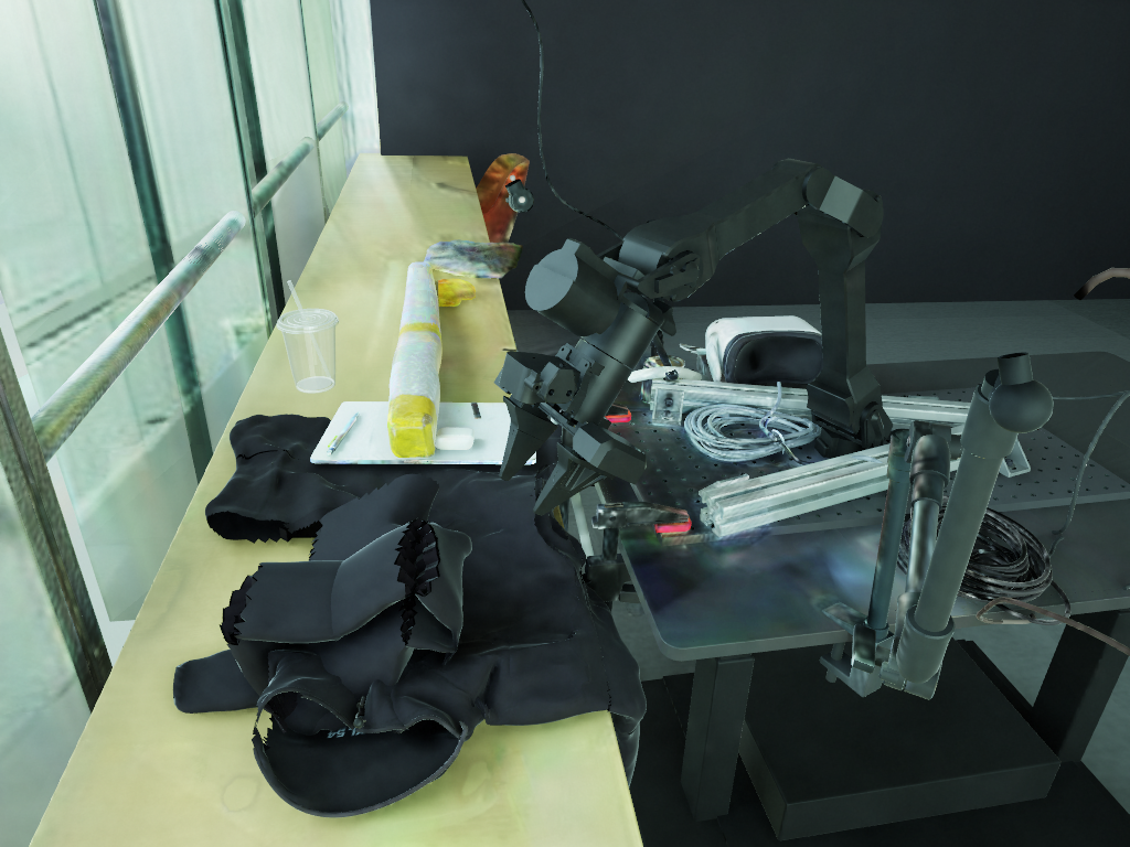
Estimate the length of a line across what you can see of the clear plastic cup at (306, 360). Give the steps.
Real size ≈ 7.3 cm
Endpoints: (289, 362), (336, 359)
Size in the image = √((336 − 289)² + (362 − 359)²) = 47 px
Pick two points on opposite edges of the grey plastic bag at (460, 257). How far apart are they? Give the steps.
Real size ≈ 22.8 cm
Endpoints: (425, 256), (517, 261)
Size in the image = √((517 − 425)² + (261 − 256)²) = 92 px
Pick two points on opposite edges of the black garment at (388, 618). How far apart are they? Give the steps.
Real size ≈ 38.0 cm
Endpoints: (222, 612), (616, 627)
Size in the image = √((616 − 222)² + (627 − 612)²) = 394 px
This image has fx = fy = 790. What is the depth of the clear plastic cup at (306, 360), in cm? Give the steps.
Distance = focal length × real size ÷ size in the image = 790 × 7.3 ÷ 47 = 122.7 cm
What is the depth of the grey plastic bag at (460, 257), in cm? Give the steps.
Distance = focal length × real size ÷ size in the image = 790 × 22.8 ÷ 92 = 195.8 cm
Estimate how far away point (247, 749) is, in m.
0.670
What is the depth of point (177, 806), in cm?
62.0
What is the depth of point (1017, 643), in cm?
182.8
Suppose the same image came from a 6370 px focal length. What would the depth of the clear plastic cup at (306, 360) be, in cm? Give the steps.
Distance = focal length × real size ÷ size in the image = 6370 × 7.3 ÷ 47 = 989.4 cm
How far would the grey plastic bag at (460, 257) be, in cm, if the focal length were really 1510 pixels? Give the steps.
Distance = focal length × real size ÷ size in the image = 1510 × 22.8 ÷ 92 = 374.2 cm
